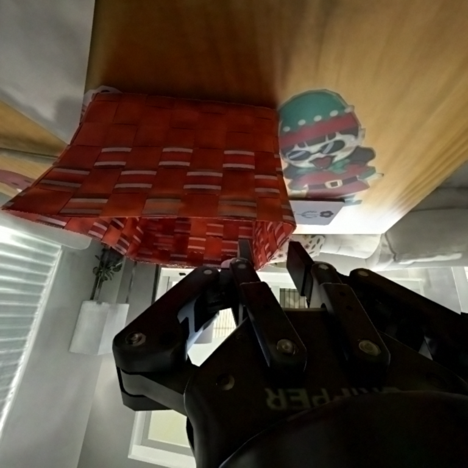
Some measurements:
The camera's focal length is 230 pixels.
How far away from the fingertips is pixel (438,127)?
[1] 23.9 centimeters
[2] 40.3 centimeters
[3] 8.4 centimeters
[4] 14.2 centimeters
4
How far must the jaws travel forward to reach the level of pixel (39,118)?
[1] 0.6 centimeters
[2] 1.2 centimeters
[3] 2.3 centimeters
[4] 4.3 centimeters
4
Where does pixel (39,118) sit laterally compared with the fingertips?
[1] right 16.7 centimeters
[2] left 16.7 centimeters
2
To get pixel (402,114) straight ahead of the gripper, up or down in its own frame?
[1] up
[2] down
1
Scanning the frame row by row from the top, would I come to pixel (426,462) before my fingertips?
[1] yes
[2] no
2
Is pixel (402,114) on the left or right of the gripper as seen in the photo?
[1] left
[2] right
2
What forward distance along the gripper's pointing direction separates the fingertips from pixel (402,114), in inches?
0.3 inches.
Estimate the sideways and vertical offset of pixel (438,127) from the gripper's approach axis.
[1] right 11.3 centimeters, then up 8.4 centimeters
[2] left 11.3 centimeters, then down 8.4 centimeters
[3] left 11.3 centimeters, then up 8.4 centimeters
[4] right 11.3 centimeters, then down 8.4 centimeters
1
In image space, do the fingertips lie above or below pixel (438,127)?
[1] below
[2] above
1
